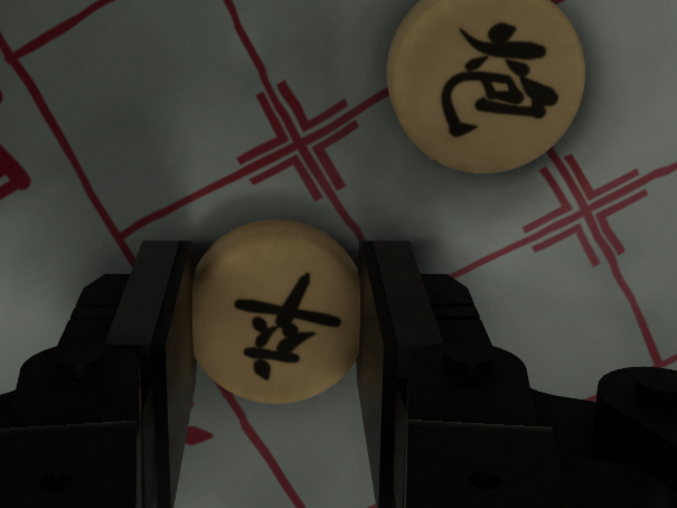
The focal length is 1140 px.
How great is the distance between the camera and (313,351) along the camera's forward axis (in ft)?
0.523

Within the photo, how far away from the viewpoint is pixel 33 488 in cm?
8.6

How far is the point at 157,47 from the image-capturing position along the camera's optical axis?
0.153 m

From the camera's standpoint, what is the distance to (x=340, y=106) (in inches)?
6.18

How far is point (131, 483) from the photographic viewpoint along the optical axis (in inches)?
3.40

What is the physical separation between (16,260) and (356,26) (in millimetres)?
59

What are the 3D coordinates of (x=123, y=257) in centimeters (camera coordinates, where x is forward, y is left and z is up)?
(16.4, 3.1, -0.1)

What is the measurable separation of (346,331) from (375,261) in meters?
0.014

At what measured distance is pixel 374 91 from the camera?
6.18 inches

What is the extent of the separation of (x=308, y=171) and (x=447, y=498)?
8.1 centimetres

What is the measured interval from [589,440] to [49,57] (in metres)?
0.087

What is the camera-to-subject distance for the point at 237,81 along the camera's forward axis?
15.5 centimetres

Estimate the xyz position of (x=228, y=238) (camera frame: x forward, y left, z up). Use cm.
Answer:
(15.8, 1.5, 0.2)

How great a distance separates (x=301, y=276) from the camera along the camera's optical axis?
0.509ft

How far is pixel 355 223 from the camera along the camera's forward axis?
0.534 ft

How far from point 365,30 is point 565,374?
0.199 ft

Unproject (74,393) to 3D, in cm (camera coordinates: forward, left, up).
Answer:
(11.1, 2.6, -1.4)

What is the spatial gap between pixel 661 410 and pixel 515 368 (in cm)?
1.5
